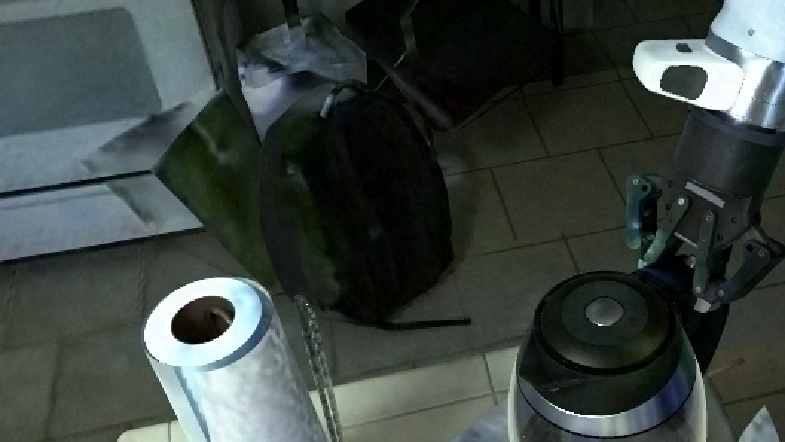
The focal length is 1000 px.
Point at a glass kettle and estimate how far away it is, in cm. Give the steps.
Location: (590, 420)
Edges: (510, 388), (705, 419)
Apparent size = √((705 − 510)² + (419 − 388)²) = 197 px
True size ≈ 14.9 cm
Depth = focal length × true size ÷ apparent size = 1000 × 14.9 ÷ 197 = 75.6 cm
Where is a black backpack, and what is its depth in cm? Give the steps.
Location: (327, 219)
Edges: (330, 82), (375, 328)
Apparent size = √((375 − 330)² + (328 − 82)²) = 250 px
True size ≈ 56.8 cm
Depth = focal length × true size ÷ apparent size = 1000 × 56.8 ÷ 250 = 227.2 cm
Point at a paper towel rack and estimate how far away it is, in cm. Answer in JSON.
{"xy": [318, 346], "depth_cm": 77.2}
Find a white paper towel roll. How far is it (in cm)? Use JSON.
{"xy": [232, 414], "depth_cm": 65.7}
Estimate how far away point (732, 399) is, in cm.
212.0
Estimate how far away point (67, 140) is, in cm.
233.2
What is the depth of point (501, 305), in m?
2.350
